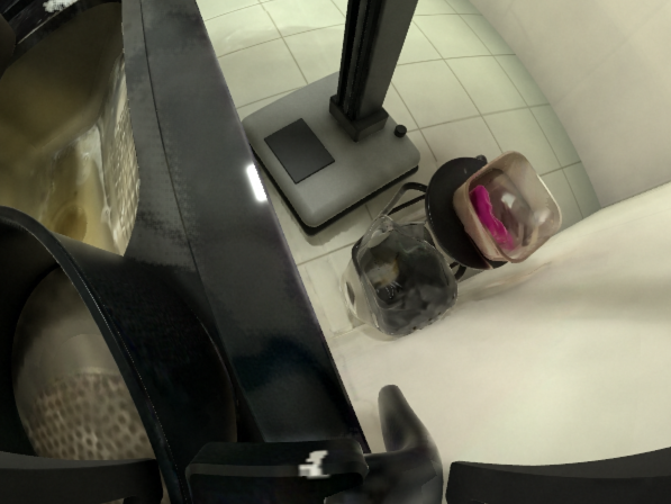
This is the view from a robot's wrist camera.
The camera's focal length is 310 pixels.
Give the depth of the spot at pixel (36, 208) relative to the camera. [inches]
13.0
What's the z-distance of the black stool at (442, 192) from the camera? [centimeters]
72.2
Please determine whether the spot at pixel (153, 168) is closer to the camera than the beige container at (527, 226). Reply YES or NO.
YES
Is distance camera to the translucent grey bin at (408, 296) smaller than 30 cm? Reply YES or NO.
NO
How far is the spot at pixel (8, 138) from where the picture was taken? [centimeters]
27.4
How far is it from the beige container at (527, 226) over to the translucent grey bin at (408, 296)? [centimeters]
36.5
